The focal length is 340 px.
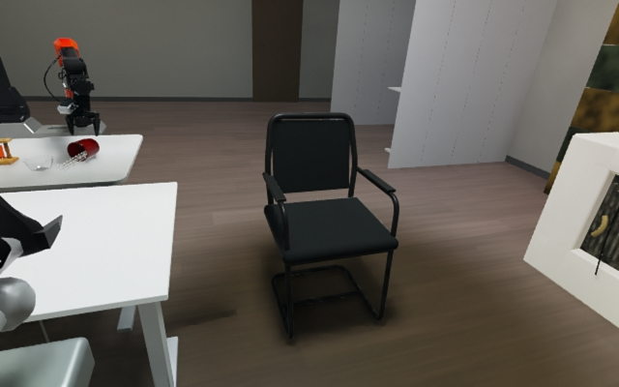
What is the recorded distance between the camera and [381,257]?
217.0 centimetres

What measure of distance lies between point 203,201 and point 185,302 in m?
1.122

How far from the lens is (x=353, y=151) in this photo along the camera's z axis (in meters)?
1.798

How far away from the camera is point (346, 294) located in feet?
5.957

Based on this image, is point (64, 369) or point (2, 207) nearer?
point (2, 207)

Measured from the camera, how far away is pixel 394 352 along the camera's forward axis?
1.525 m

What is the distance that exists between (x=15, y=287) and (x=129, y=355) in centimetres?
114.6

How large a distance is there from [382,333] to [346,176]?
80.5 centimetres

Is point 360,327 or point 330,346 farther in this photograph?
point 360,327

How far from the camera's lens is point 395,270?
206.2 cm

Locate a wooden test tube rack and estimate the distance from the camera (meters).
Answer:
[3,163], 1.271 meters

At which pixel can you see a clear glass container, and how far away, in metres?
(35, 161), 1.266 metres

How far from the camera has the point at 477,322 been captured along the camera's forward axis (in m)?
1.718

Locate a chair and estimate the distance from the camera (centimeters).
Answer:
(309, 142), 173.4 centimeters

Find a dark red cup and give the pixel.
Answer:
(78, 146)

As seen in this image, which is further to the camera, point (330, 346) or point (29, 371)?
point (330, 346)

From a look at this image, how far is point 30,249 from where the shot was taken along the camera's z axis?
0.507 m

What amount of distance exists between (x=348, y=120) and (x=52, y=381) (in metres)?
1.527

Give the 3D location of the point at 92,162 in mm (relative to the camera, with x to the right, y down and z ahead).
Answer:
(-870, -126, 1356)

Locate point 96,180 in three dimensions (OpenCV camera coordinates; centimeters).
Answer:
(-76.0, -4.7, 120.6)

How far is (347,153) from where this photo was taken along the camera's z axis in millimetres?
1810
